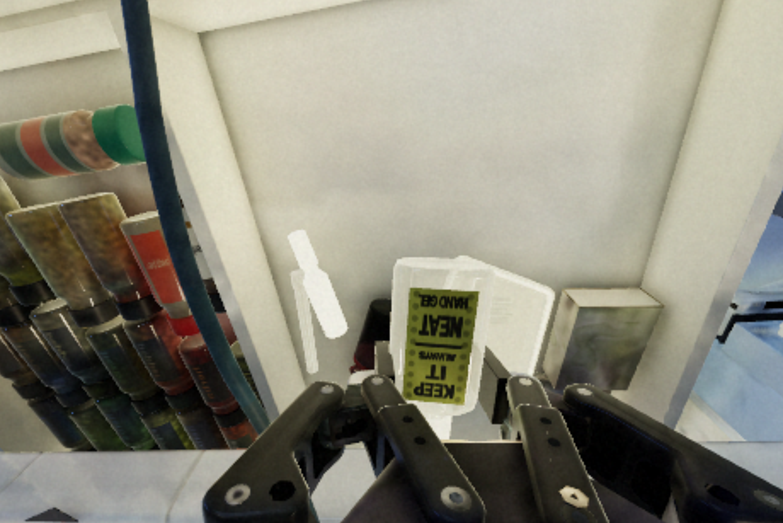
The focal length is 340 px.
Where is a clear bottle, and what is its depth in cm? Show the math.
Pixel: (429, 334)
Edges: (436, 418), (445, 259)
Size in pixels = sqrt((445 - 436)^2 + (418 - 259)^2) = 159 px
True size: about 7.3 cm
Distance from the camera = focal length * true size / size in pixels = 340 * 7.3 / 159 = 15.6 cm
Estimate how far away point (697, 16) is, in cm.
21.4
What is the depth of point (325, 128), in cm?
26.4
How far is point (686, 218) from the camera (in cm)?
25.1
